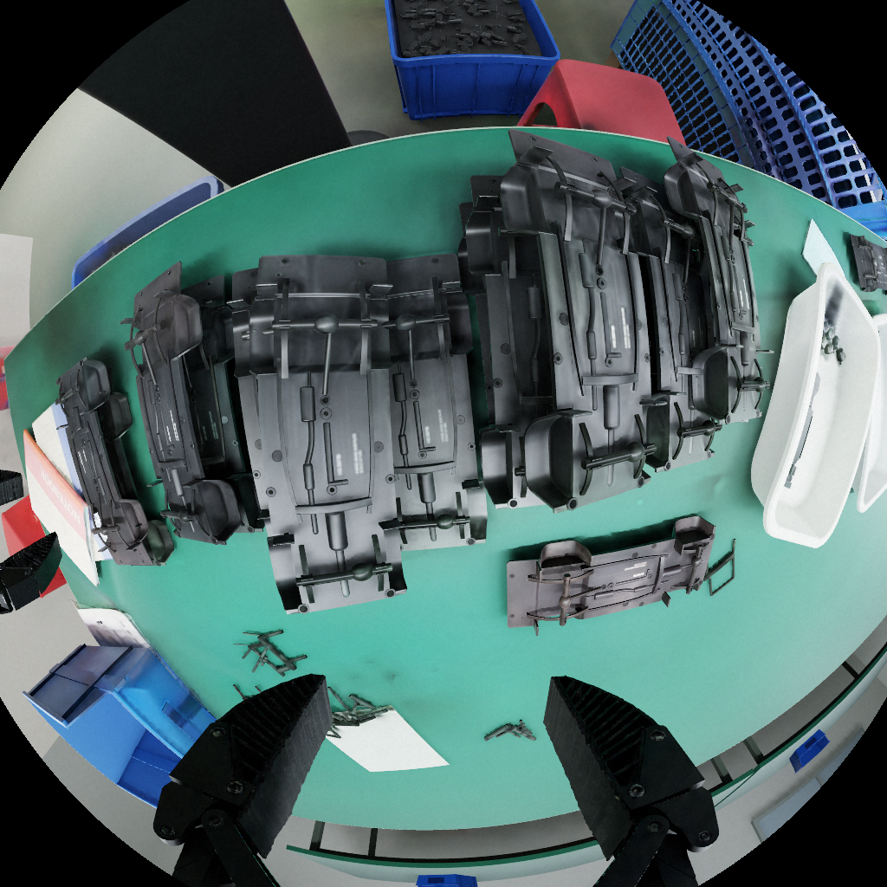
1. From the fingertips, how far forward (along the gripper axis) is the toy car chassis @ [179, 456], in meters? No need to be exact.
0.07 meters
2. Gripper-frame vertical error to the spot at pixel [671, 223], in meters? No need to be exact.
0.23 meters up
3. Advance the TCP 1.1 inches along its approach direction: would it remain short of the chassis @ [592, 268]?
Nope
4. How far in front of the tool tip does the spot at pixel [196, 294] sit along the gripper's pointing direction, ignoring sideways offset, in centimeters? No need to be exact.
7 centimeters
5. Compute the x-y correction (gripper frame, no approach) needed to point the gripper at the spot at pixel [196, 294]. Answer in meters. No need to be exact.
0.18 meters to the left, then 0.22 meters up
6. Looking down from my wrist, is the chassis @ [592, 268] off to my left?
Nope
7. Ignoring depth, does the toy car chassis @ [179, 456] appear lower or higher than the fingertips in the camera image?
Higher
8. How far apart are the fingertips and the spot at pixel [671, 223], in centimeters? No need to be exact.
27 centimeters
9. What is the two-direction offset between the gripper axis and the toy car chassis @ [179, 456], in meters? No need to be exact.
0.18 meters to the left, then 0.10 meters up
